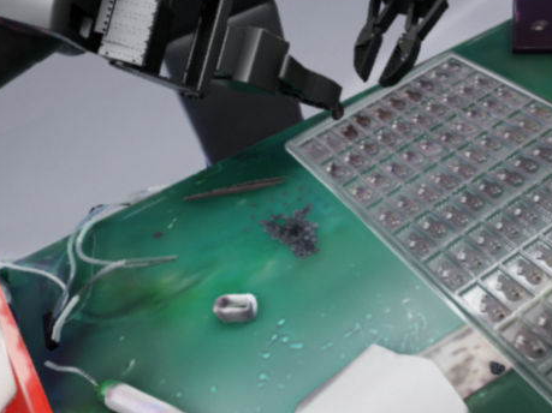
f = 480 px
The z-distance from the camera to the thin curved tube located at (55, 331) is 50.7 centimetres.
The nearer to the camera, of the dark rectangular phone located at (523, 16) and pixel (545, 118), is pixel (545, 118).
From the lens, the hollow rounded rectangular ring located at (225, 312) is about 47.4 centimetres away.
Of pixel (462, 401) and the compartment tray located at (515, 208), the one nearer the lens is pixel (462, 401).
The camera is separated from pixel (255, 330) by 47.7 centimetres.
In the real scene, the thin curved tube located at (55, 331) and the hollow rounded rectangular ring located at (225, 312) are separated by 18.2 centimetres, point to point.
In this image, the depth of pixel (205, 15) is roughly 48.7 centimetres.
